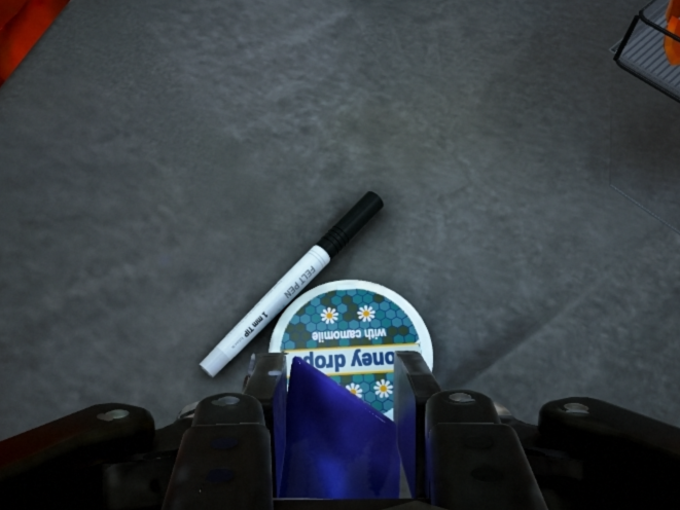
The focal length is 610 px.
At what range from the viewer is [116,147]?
0.382 metres

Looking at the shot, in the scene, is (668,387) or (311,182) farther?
(311,182)

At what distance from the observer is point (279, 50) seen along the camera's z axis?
42.1 cm

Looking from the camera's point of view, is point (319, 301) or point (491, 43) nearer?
point (319, 301)

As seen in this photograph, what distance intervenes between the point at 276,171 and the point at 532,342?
17.6 cm

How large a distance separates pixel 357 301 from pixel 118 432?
21.0cm

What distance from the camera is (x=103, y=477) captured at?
3.81 inches

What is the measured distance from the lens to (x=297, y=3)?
0.446m

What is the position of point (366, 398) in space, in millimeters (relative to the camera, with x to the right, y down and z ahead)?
(12, 65, 278)

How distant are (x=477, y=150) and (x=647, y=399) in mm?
167

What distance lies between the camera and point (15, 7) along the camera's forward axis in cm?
106.3

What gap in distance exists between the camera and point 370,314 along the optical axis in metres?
0.299

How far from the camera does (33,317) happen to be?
0.324m

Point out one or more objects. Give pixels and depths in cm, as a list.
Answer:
- felt-tip pen (294,275): 32.0 cm

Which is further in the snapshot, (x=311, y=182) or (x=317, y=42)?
(x=317, y=42)

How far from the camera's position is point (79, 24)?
17.34 inches

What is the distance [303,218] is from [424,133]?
0.097 metres

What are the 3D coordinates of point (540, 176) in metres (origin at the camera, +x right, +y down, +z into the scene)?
(0.118, -0.046, 0.364)
